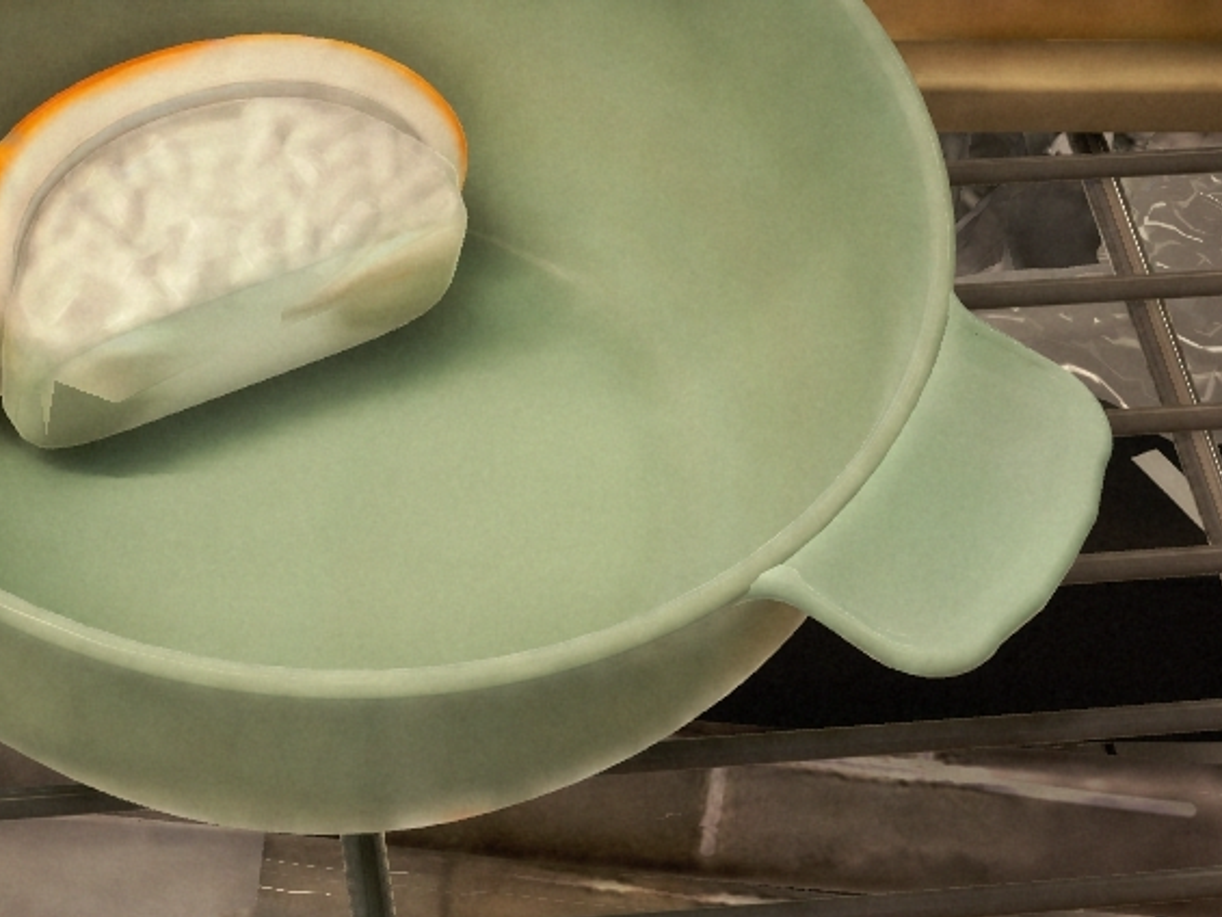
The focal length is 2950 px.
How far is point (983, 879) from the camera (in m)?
0.94
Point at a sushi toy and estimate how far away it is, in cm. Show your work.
Location: (174, 176)
Edge pixels: (134, 58), (254, 382)
Span in the image = √((254 − 134)² + (382 − 58)²) = 346 px
Physical span ≈ 3.7 cm
Depth = focal length × physical span / span in the image = 2950 × 3.7 / 346 = 31.5 cm
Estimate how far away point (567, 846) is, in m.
0.94
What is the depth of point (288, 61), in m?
0.31
